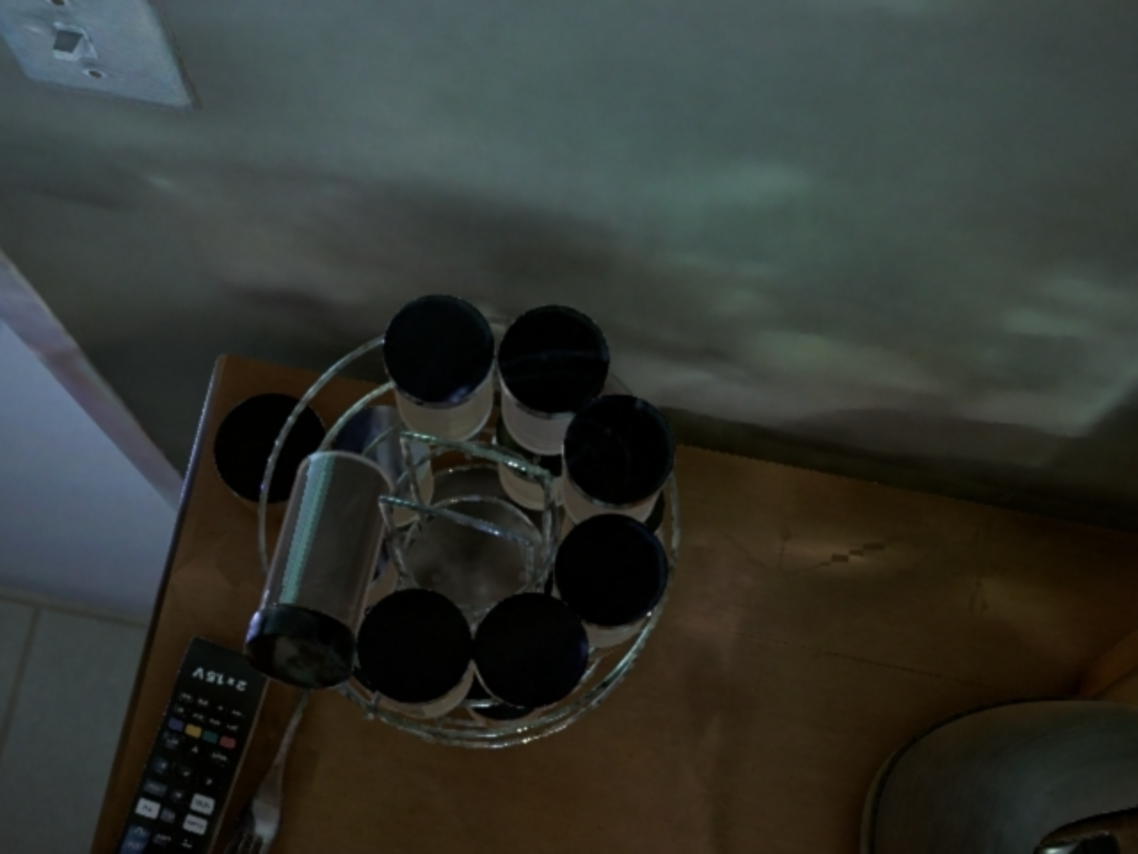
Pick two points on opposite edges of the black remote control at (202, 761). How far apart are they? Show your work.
Physical size: about 4.4 cm
Edge pixels: (152, 743), (238, 774)
Size in the image = sqrt((238 - 152)^2 + (774 - 743)^2) = 91 px
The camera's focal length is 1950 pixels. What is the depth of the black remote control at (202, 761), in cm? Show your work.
Depth = focal length * physical size / size in the image = 1950 * 4.4 / 91 = 94.3 cm
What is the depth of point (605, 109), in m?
0.683
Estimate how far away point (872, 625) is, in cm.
99.3
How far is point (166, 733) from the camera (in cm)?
94.6
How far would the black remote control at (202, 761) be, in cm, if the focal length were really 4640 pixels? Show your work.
Depth = focal length * physical size / size in the image = 4640 * 4.4 / 91 = 224.4 cm
